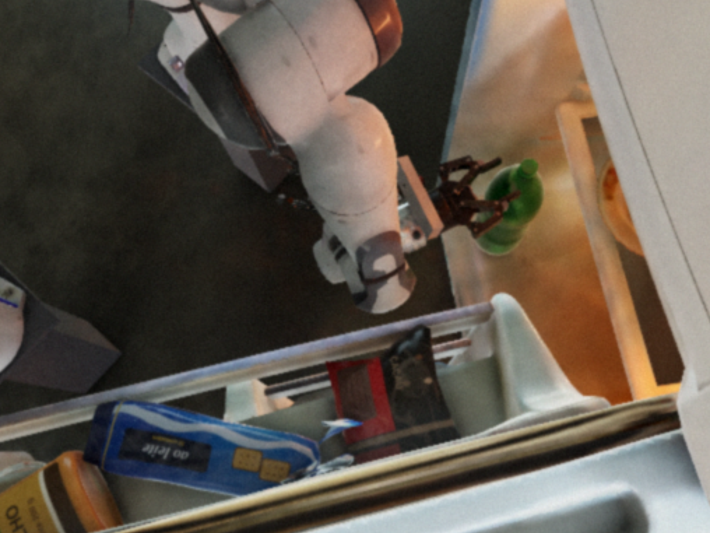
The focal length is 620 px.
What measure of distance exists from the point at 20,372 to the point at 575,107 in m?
1.054

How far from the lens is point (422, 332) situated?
0.418 meters

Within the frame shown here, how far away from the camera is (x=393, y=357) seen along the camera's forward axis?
412mm

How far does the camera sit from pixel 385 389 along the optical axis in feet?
1.320

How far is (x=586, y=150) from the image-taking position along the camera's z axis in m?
0.976

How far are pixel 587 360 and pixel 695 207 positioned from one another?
111.0 cm

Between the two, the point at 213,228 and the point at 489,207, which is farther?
the point at 213,228

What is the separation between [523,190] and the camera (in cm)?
106.9

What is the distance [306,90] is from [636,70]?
364mm

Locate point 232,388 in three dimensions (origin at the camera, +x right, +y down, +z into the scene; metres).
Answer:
(-0.097, 0.097, 0.497)

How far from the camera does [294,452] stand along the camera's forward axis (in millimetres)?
393

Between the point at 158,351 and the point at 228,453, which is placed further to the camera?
the point at 158,351

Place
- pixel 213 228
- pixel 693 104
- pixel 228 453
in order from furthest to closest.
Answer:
pixel 213 228
pixel 228 453
pixel 693 104

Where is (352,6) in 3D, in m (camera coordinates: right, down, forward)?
(-0.002, -0.235, 0.567)

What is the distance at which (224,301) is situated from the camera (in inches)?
55.53

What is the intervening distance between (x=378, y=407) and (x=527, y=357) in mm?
103

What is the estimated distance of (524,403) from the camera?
38.7 cm
